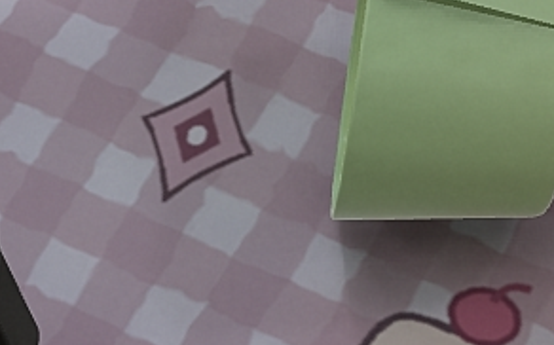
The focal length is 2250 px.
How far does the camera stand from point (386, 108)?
42.1 cm

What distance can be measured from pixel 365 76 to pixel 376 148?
0.015m

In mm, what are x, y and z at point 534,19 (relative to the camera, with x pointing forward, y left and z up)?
(424, -48, 29)

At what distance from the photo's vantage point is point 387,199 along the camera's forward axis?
0.436m

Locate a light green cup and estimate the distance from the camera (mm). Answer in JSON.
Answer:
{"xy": [473, 54], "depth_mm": 422}

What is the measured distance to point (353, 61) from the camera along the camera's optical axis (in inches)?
18.99

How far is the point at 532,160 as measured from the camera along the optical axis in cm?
42.9

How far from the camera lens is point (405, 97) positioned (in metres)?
0.421

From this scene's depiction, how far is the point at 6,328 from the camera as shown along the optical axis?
305 millimetres

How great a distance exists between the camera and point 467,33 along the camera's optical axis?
1.385ft

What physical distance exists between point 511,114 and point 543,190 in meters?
0.019

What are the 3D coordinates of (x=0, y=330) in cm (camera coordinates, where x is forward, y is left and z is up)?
(30.2, 3.7, -2.1)

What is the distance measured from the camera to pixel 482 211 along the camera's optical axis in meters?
0.443
